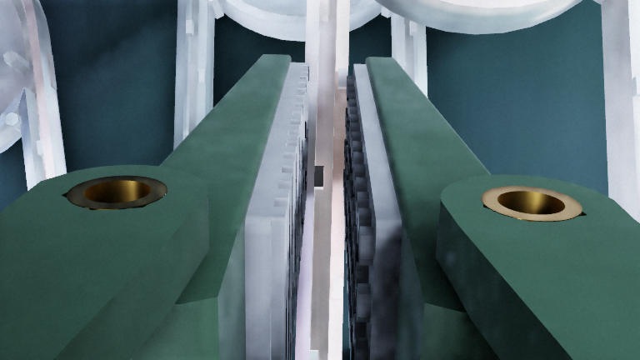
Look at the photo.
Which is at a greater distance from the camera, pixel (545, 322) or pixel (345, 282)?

pixel (345, 282)

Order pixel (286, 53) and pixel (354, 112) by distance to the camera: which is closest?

pixel (354, 112)

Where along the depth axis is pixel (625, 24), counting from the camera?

5 in

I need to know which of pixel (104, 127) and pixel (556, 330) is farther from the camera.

pixel (104, 127)

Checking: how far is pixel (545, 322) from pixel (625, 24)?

4 in

